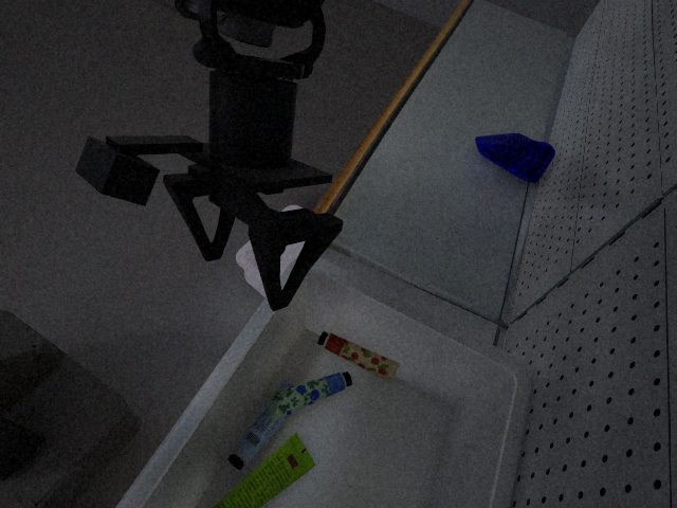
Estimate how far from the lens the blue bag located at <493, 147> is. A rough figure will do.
34 in
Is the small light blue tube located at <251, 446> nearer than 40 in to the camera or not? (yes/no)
yes
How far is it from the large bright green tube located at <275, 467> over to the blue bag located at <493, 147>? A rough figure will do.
29 in
